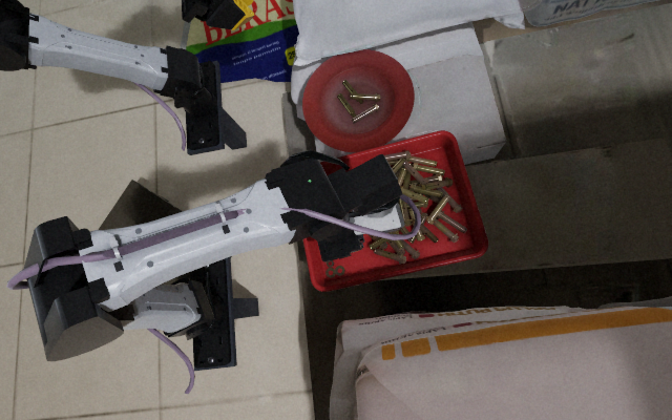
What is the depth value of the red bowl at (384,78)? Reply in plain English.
Somewhere near 76.4 centimeters.
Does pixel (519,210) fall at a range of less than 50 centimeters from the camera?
No.
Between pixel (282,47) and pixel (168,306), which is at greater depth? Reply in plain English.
Pixel (282,47) is further away.
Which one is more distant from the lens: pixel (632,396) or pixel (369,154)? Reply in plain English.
Pixel (369,154), it's more distant.
